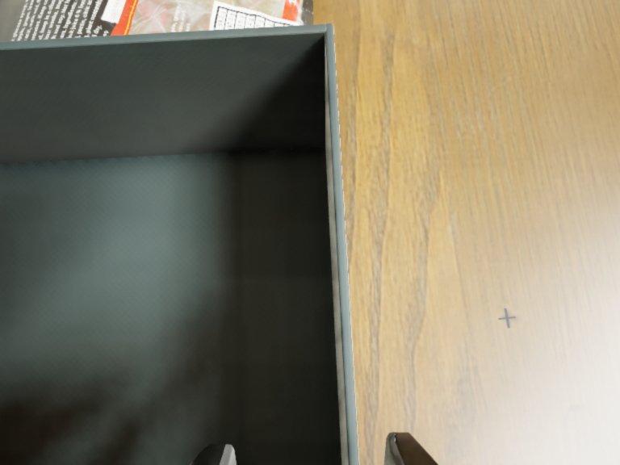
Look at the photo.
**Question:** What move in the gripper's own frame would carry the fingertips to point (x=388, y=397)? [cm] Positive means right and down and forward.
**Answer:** (3.0, 5.2, 8.0)

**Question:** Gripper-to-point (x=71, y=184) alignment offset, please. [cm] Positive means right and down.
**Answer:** (-9.5, -1.5)

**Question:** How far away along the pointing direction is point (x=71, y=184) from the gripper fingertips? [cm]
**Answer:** 13.2

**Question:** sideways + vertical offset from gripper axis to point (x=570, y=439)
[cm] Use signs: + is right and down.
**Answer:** (9.4, 6.2)

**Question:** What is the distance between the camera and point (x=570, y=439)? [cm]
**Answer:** 18.1

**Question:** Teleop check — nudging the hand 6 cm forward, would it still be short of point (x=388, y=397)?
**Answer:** yes

